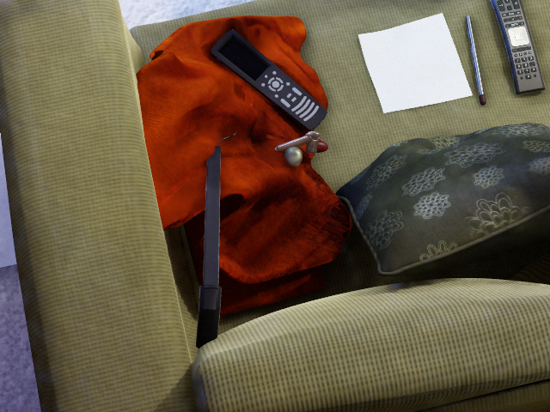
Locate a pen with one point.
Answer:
(469, 27)

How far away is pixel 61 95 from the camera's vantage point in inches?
67.64

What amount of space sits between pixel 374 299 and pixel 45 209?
1.556 ft

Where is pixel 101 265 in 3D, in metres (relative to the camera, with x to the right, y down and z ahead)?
(-0.238, 0.082, 1.610)

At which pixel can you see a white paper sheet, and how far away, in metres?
[403, 75], 2.100 metres

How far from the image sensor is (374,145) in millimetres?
2058

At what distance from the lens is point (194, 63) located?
1967 mm

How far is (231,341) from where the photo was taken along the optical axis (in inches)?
61.30

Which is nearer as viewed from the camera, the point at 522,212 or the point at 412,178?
the point at 522,212

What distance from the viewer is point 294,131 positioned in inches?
79.95

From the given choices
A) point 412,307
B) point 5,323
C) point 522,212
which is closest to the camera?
point 412,307

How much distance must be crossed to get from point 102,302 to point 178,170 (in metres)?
0.324

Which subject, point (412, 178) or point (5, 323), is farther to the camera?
point (5, 323)

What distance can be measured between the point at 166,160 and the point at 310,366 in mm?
526

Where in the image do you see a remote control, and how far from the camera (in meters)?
(526,78), 2.102 meters

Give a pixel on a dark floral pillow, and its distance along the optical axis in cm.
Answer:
(404, 205), 169.3 cm

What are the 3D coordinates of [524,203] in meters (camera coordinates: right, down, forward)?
(0.351, -0.003, 1.650)

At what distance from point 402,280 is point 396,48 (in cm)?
42.9

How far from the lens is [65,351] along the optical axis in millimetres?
1574

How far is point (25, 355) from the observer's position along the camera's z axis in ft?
7.587

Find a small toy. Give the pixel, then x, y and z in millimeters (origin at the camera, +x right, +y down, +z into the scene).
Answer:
(294, 160), at (32, -75, 1958)

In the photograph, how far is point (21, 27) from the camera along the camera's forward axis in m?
1.764
